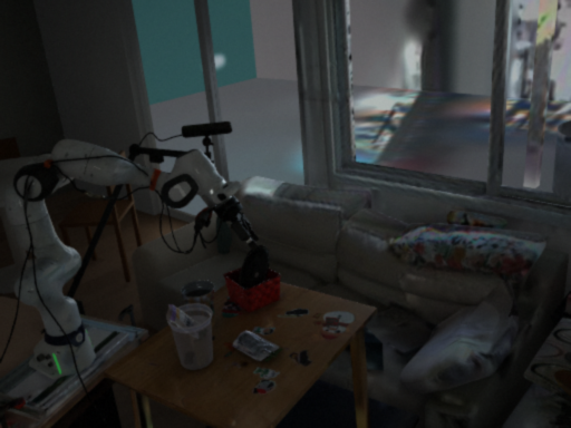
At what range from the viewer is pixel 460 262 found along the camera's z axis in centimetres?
252.1

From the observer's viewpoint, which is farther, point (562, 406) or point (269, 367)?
point (562, 406)

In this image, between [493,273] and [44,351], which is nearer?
[44,351]

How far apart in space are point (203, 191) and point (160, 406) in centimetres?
151.1

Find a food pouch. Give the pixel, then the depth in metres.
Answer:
(245, 338), 1.566 metres

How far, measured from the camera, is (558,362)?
2001mm

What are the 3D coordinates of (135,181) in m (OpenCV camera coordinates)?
(-0.456, -0.100, 1.751)

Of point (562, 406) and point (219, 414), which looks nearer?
point (219, 414)

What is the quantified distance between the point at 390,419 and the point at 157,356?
2.986 feet

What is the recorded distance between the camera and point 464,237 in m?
2.564

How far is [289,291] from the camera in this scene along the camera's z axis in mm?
1830

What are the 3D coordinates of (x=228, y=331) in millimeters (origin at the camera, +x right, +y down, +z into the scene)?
(-164, 336, 1648)

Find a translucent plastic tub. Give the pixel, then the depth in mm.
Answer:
(201,348), 1471 mm

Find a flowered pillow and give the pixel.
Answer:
[507, 263]

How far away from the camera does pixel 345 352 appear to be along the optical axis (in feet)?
7.693

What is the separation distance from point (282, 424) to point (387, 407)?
15.03 inches

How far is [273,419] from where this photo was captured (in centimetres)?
130.8

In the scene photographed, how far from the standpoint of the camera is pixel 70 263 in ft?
5.974

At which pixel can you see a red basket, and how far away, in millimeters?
[262, 294], 1734 millimeters

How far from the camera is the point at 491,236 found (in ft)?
8.183

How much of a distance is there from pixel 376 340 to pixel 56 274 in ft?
4.053
